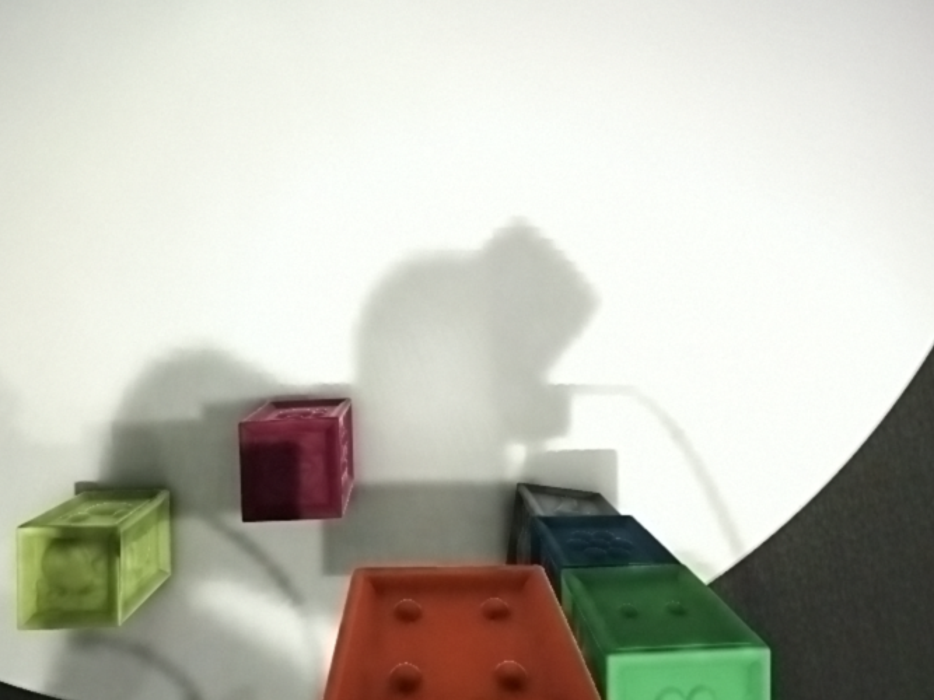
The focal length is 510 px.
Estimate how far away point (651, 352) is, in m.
0.323
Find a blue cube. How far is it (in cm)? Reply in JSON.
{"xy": [636, 543], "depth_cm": 24.2}
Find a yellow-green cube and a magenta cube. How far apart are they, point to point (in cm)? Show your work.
Yellow-green cube: pixel (59, 581), depth ≈ 26.7 cm
Magenta cube: pixel (296, 476), depth ≈ 26.9 cm
Difference across the image ≈ 13.6 cm
Depth difference = 26.9 - 26.7 = 0.2 cm
Distance = √(difference across the image² + depth difference²) = √(13.6² + 0.2²) = 13.6 cm
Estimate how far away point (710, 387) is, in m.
0.323
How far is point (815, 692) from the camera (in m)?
1.079
